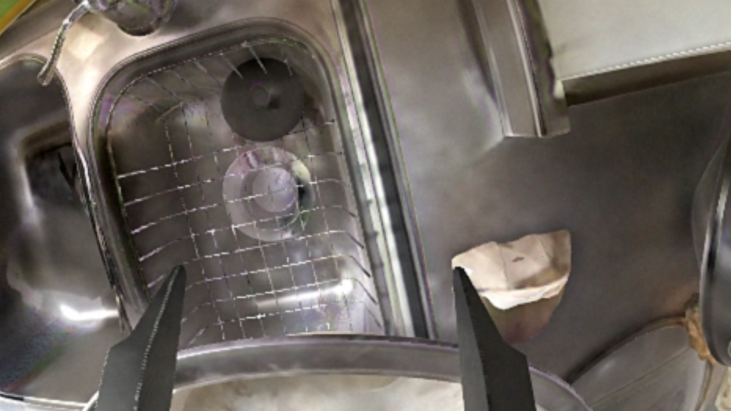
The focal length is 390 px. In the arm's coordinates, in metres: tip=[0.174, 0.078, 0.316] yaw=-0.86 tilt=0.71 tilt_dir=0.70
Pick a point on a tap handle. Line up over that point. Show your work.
Tap handle: at (85, 5)
Where the gripper would land: (333, 169)
Error right in the picture ≈ -0.148 m
Error up in the picture ≈ 0.119 m
Picture right, in the arm's axes = (cos(yaw), sin(yaw)) = (cos(-0.86), sin(-0.86)) = (0.652, -0.758)
Picture up, in the arm's axes = (-sin(yaw), cos(yaw)) = (0.758, 0.652)
Move = error right · picture right + error up · picture up = -0.148 · (0.652, -0.758) + 0.119 · (0.758, 0.652) = (-0.006, 0.190) m
New position = tip + move = (0.174, 0.078) + (-0.006, 0.190) = (0.168, 0.268) m
Length of the move = √((-0.006)² + 0.190²) = 0.190 m
Lined up already (within 0.02 m)? 0.190 ≥ 0.02, so no
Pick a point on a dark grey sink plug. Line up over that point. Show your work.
Dark grey sink plug: at (284, 96)
Where the gripper would land: (333, 169)
Error right in the picture ≈ -0.041 m
Error up in the picture ≈ 0.071 m
Picture right, in the arm's axes = (cos(yaw), sin(yaw)) = (cos(-0.86), sin(-0.86)) = (0.652, -0.758)
Picture up, in the arm's axes = (-sin(yaw), cos(yaw)) = (0.758, 0.652)
Move = error right · picture right + error up · picture up = -0.041 · (0.652, -0.758) + 0.071 · (0.758, 0.652) = (0.027, 0.077) m
New position = tip + move = (0.174, 0.078) + (0.027, 0.077) = (0.201, 0.155) m
Length of the move = √(0.027² + 0.077²) = 0.082 m
Lined up already (within 0.02 m)? 0.082 ≥ 0.02, so no
